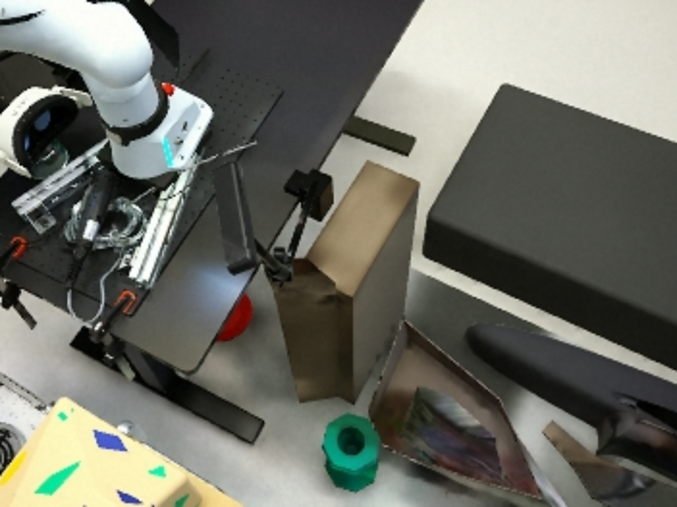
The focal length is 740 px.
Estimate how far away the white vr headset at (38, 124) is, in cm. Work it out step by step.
Physical size ≈ 10.9 cm
Opposite edges: (12, 102), (55, 138)
Size in the image = √((55 − 12)² + (138 − 102)²) = 56 px
Depth = focal length × physical size ÷ size in the image = 740 × 10.9 ÷ 56 = 144.0 cm
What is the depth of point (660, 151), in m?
2.01
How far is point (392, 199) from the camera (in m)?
1.50
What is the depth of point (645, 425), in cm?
169.7
